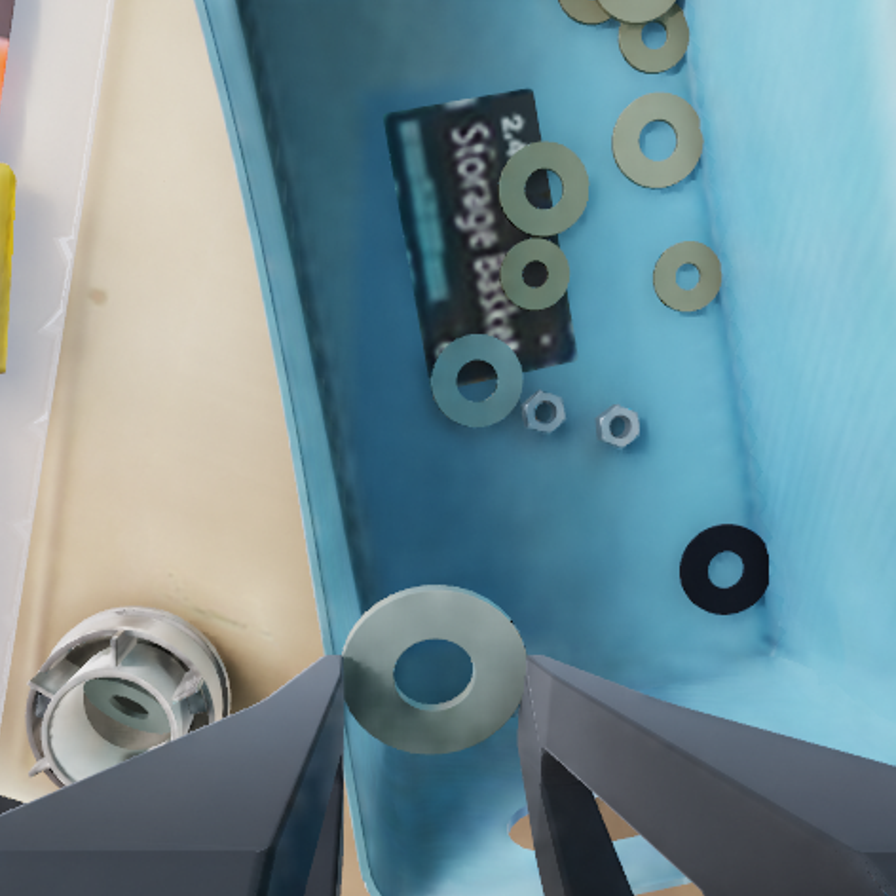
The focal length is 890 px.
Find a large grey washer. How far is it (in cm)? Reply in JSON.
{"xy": [367, 674], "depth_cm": 12.1}
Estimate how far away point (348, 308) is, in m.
0.227
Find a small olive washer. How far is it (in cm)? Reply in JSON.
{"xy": [522, 291], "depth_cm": 22.6}
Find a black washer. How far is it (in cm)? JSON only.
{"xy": [754, 559], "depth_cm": 23.6}
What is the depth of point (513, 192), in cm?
22.2
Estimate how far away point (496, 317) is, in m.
0.228
